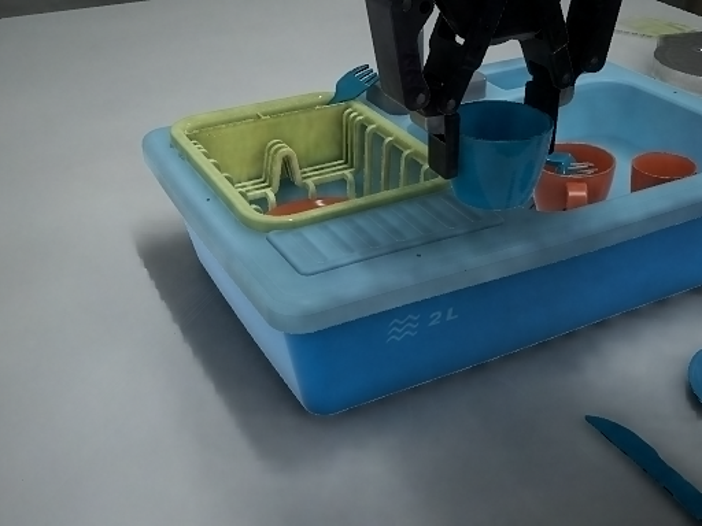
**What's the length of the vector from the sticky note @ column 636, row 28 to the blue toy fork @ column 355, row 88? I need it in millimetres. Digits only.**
619

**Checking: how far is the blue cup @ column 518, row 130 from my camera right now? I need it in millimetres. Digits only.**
506

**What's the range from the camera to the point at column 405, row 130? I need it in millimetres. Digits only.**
634

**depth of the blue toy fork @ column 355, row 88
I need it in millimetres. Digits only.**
665

